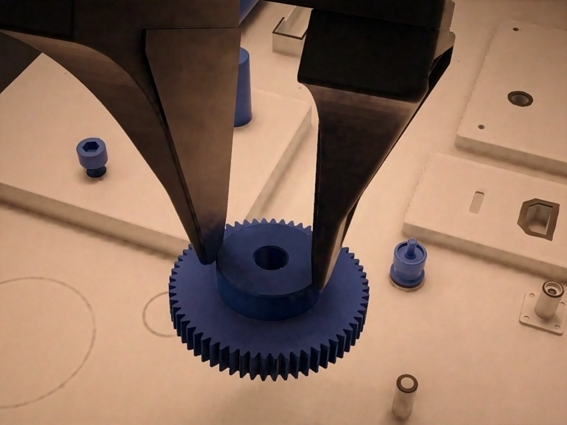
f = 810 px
Prompt: Based on this photo, what's the distance between point (248, 110) and point (49, 387)? (in centimetres) Format: JSON
Response: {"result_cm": 15.8}

Prompt: From the camera's point of view, which is nearer: point (248, 148) or point (231, 241)? Format: JSON
Response: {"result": "point (231, 241)"}

Prompt: Which has the larger depth value, point (223, 109) or point (248, 110)? Format: JSON
Response: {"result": "point (248, 110)"}

Prompt: Compute the depth of point (49, 387) in camera coordinates. (in centimetres) Format: JSON
Response: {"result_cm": 30.8}

Prompt: Between point (420, 159) and point (370, 57), which is at greater depth? Format: JSON
Response: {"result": "point (420, 159)"}

Prompt: How far is point (223, 109) from point (231, 241)? (in centimetres) Format: JSON
Response: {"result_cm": 4.4}

Prompt: how far point (248, 148) from point (370, 57)
(in centimetres) Format: JSON
Response: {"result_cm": 25.4}

